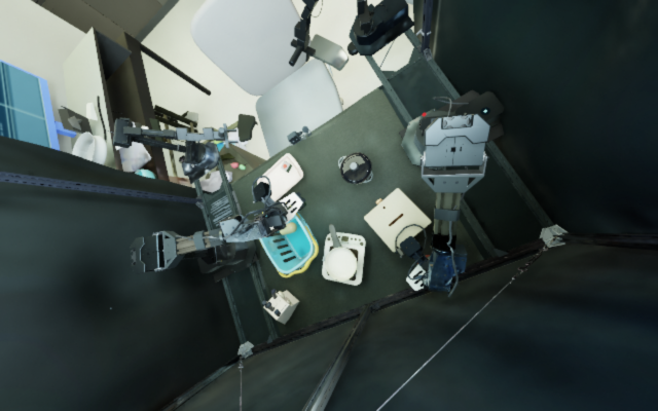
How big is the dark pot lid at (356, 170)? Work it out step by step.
Physical span ≈ 11.8 cm
Edges: (356, 152), (356, 183)
Span in the image = 183 - 152 = 31 px
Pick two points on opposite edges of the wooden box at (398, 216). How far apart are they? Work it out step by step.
Physical span ≈ 14.6 cm
Edges: (378, 234), (414, 203)
Span in the image = √((414 - 378)² + (234 - 203)²) = 48 px
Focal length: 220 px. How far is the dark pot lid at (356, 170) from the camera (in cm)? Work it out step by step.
Distance = focal length · physical span / span in the image = 220 · 11.8 / 31 = 83.7 cm
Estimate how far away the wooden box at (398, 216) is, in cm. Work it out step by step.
Distance = focal length · physical span / span in the image = 220 · 14.6 / 48 = 66.9 cm
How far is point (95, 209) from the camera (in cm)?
72.1
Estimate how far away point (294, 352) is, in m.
0.693
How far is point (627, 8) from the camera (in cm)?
33.2
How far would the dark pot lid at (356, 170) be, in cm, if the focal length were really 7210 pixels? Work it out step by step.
Distance = focal length · physical span / span in the image = 7210 · 11.8 / 31 = 2744.5 cm
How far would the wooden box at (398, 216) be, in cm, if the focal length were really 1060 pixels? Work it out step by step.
Distance = focal length · physical span / span in the image = 1060 · 14.6 / 48 = 322.4 cm
